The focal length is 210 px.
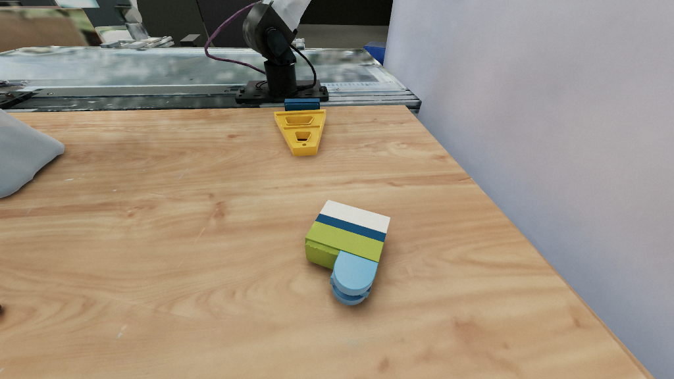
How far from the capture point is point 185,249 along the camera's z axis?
200 mm

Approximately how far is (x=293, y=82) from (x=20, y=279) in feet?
1.446

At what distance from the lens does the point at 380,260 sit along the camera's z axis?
19.7 centimetres

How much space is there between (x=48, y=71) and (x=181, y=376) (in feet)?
2.924

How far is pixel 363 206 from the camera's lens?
0.808ft

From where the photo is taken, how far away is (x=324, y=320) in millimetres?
161

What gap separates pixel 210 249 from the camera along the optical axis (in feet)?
0.658

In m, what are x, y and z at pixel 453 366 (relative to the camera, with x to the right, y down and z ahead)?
(0.078, 0.119, 0.143)

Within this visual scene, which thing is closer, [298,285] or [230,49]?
[298,285]

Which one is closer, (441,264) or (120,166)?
(441,264)

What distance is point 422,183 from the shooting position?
0.280 metres

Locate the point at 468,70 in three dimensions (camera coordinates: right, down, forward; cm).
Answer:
(21.3, -19.4, 34.5)

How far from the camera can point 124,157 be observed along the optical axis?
0.301 meters

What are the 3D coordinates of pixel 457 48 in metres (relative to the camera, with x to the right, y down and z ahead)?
(0.208, -0.243, 0.365)

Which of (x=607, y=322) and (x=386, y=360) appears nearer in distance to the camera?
(x=386, y=360)

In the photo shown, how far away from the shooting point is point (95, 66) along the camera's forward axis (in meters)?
0.602

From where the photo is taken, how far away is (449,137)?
0.401 m

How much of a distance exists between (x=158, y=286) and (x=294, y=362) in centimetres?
12.8

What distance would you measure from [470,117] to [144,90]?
673 millimetres

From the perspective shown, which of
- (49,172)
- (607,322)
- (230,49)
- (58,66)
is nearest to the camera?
(607,322)

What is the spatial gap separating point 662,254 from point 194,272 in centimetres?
37.7

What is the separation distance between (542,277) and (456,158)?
242mm

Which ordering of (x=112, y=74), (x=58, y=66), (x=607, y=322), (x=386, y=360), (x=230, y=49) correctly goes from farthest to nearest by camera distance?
(x=230, y=49), (x=58, y=66), (x=112, y=74), (x=607, y=322), (x=386, y=360)
